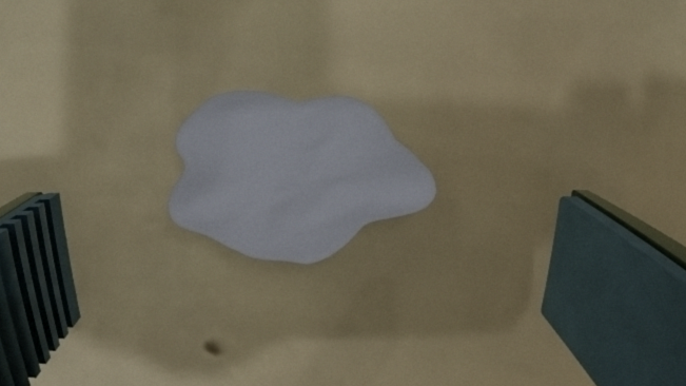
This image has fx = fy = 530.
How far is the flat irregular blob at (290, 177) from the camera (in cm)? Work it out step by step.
True size: about 6.3 cm
Endpoints: (183, 171), (436, 187)
Size in pixels = sqrt((436 - 183)^2 + (187 - 171)^2) = 254 px
Distance = focal length * true size / size in pixels = 530 * 6.3 / 254 = 13.1 cm
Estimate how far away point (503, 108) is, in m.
0.138
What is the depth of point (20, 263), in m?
0.070
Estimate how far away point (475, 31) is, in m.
0.135
